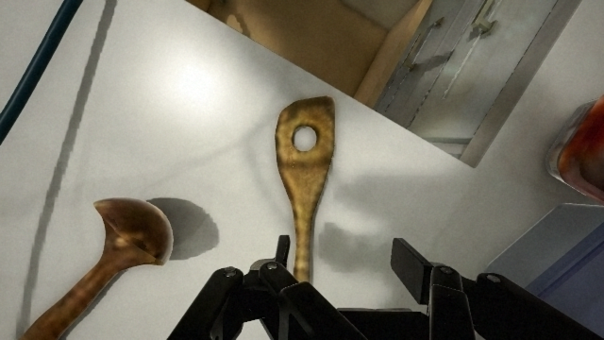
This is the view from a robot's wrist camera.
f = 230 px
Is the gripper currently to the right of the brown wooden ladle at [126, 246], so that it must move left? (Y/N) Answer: Y
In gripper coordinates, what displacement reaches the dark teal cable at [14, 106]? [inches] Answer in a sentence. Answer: Measured from the fingertips in the gripper's frame, the dark teal cable at [14, 106] lies 9.7in left, 3.9in up and 1.5in forward.
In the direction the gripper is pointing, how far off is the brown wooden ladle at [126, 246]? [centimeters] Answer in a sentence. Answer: For the fingertips to be even with the brown wooden ladle at [126, 246], the arm must advance 7.5cm.
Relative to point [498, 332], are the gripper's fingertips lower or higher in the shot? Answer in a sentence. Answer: The gripper's fingertips are higher in the shot.
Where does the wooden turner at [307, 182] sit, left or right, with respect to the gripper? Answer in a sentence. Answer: The wooden turner at [307, 182] is positioned to the gripper's left.
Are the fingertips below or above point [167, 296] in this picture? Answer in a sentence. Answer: The fingertips appear above point [167, 296] in the picture.
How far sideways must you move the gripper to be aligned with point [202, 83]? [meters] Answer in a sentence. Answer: I need to move sideways to line up with point [202, 83], and the move is 0.119m left.
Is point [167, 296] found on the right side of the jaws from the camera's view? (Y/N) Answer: N
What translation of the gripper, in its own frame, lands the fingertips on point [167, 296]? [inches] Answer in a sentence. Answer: The fingertips will meet point [167, 296] after a gripper-frame move of 6.7in left, 3.8in down and 3.2in forward.
